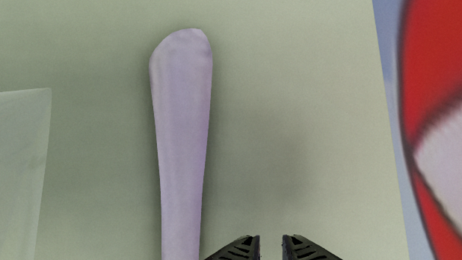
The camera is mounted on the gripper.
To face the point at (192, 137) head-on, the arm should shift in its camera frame up.
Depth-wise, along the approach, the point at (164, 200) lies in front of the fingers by 34 millimeters.
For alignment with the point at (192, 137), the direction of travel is left.
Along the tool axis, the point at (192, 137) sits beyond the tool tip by 41 millimeters.
